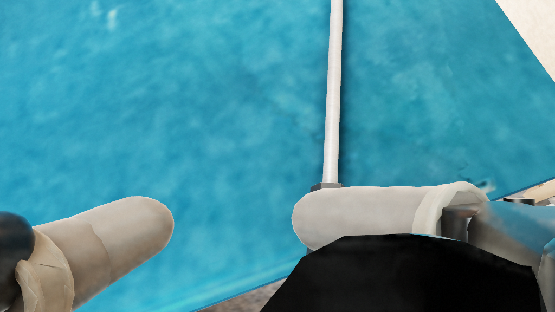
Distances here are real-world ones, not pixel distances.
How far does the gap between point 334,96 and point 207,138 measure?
0.070 meters

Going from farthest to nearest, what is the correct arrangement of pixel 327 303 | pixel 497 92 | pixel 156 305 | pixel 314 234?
pixel 497 92, pixel 156 305, pixel 314 234, pixel 327 303

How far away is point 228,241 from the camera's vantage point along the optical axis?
0.553 feet

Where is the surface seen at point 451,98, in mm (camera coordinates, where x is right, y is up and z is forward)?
(93, 30, 188)

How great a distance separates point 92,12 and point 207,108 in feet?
0.354

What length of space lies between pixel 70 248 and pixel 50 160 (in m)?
0.148

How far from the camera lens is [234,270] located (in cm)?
16.4

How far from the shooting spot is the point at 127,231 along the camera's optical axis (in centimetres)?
8.0

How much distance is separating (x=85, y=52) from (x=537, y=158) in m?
0.256

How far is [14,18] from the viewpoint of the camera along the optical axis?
0.229 meters

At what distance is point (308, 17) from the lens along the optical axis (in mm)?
214

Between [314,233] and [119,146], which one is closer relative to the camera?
[314,233]

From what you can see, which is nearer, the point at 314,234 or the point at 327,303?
the point at 327,303

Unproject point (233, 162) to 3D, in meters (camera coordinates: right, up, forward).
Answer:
(-0.023, -0.004, 0.183)

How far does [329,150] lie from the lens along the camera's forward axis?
170mm

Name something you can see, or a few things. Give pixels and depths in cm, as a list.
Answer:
- rod (335,76): 18.6 cm

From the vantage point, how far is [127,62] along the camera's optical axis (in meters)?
0.210

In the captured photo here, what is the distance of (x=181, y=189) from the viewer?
0.179 meters
